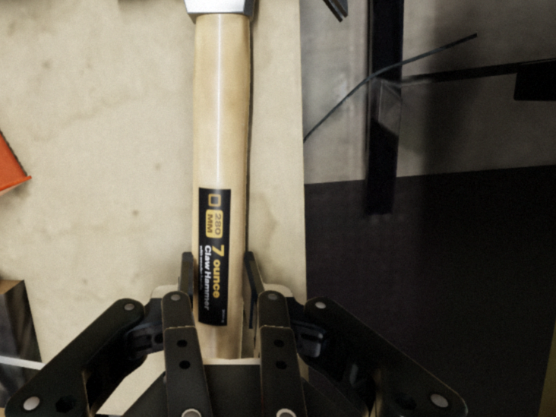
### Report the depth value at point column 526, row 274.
approx. 124.1 centimetres

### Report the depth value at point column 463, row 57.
approx. 106.0 centimetres

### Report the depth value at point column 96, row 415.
approx. 93.7 centimetres

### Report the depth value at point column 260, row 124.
approx. 17.8 centimetres

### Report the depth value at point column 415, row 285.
approx. 124.8 centimetres

